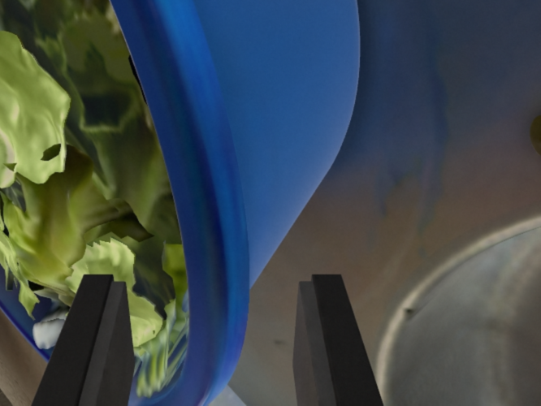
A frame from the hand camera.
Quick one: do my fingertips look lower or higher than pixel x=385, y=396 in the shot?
higher
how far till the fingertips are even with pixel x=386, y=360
12.4 cm
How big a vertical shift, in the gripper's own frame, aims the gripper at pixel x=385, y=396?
down: 17.6 cm
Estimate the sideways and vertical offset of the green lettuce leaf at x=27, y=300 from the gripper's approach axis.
left: 8.7 cm; down: 8.0 cm
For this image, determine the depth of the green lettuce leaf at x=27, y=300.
26.0 cm
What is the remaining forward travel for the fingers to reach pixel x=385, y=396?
12.5 cm
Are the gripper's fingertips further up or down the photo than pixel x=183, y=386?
up
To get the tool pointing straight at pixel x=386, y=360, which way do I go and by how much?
right: 8.9 cm; down: 14.6 cm
